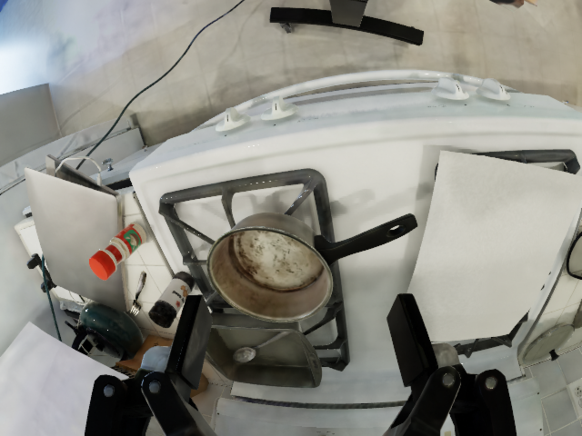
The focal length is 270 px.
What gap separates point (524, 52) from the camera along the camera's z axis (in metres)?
0.74

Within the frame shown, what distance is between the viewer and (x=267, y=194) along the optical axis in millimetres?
388

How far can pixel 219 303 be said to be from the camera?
484 mm

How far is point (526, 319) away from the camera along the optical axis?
36.4 cm

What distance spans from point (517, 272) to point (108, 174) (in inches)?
30.79

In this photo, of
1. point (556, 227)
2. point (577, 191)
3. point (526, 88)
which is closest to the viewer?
point (577, 191)

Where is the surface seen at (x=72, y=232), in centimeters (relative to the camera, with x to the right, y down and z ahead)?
(-44.7, 2.9, 41.4)

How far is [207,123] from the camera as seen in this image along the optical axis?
47.2cm

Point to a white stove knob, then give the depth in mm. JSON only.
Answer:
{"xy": [498, 91], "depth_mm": 263}

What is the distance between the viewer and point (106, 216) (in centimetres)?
40.0

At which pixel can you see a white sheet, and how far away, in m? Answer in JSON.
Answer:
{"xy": [505, 259], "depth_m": 0.303}

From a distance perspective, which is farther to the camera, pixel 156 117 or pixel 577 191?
pixel 156 117

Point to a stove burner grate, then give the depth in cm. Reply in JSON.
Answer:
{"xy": [229, 187], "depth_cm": 34.9}

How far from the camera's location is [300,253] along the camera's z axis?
0.36 meters

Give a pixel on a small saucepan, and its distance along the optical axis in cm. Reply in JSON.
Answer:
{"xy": [265, 285], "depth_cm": 40.2}

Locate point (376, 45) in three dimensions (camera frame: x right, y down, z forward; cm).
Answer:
(37.1, -74.3, 93.7)

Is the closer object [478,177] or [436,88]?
[478,177]

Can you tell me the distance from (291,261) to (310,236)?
7.3cm

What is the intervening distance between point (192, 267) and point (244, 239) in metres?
0.15

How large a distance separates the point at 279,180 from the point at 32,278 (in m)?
1.04

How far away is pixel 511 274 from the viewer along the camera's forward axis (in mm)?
311
